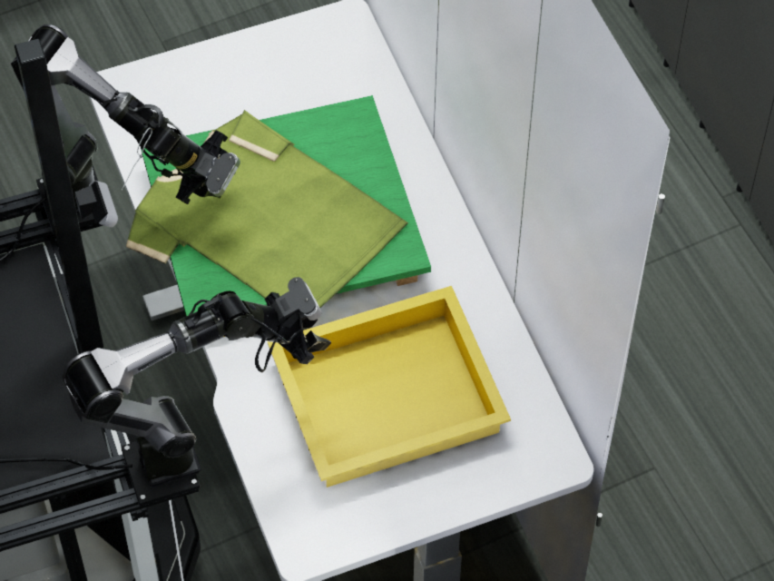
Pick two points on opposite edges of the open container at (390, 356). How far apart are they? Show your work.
Real size ≈ 36.1 cm
Edges: (295, 415), (482, 355)
Size in pixels = sqrt((482 - 295)^2 + (415 - 355)^2) = 196 px
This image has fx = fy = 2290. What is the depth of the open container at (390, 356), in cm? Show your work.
Distance from the camera = focal length * real size / size in pixels = 2290 * 36.1 / 196 = 421.8 cm
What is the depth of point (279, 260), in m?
4.271
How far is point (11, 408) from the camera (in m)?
4.188
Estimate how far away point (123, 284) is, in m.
5.206
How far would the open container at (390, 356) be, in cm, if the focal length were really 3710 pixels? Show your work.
Distance from the camera = focal length * real size / size in pixels = 3710 * 36.1 / 196 = 683.3 cm
